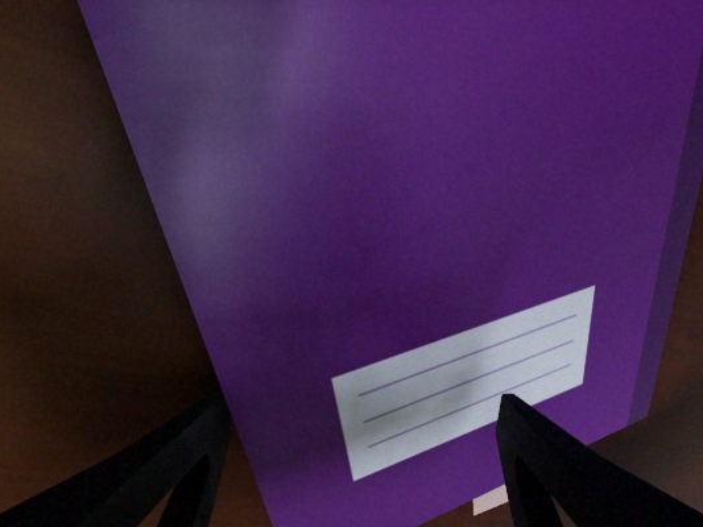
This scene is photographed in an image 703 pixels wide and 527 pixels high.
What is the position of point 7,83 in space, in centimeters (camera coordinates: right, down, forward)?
(-6.7, -3.5, 8.9)

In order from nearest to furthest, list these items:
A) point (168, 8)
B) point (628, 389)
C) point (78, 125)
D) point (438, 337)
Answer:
point (168, 8) → point (78, 125) → point (438, 337) → point (628, 389)

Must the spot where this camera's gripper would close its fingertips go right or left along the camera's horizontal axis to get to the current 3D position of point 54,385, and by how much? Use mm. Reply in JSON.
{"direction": "left", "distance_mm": 79}

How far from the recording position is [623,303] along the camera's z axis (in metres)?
0.139

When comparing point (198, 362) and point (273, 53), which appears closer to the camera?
point (273, 53)

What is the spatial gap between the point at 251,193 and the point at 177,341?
55 mm

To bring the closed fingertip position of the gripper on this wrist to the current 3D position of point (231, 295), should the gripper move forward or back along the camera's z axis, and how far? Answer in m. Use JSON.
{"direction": "back", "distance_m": 0.018}

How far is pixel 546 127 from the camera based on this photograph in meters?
0.103

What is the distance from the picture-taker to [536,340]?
0.434ft

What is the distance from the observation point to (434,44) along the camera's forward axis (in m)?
0.087

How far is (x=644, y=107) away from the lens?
110 millimetres

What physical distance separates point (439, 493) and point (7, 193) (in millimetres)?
147

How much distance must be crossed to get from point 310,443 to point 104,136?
89 millimetres

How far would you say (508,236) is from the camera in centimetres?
11.2

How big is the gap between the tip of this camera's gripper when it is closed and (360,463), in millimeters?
25

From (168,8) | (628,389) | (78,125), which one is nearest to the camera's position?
(168,8)

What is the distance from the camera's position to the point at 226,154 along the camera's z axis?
0.083m

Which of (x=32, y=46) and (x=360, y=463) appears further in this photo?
(x=360, y=463)

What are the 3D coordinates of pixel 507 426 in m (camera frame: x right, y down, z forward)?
(0.038, 0.040, 0.104)

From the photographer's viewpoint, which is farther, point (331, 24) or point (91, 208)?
point (91, 208)

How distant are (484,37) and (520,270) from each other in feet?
0.197

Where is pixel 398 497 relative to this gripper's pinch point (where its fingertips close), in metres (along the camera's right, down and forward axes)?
(0.012, 0.037, 0.027)

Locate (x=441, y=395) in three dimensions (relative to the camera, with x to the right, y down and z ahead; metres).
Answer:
(0.027, 0.039, 0.128)

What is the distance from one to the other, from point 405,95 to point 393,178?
1.7 cm

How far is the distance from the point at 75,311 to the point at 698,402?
26.2 cm

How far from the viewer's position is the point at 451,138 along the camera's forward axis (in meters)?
0.096

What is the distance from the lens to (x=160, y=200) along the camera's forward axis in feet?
0.272
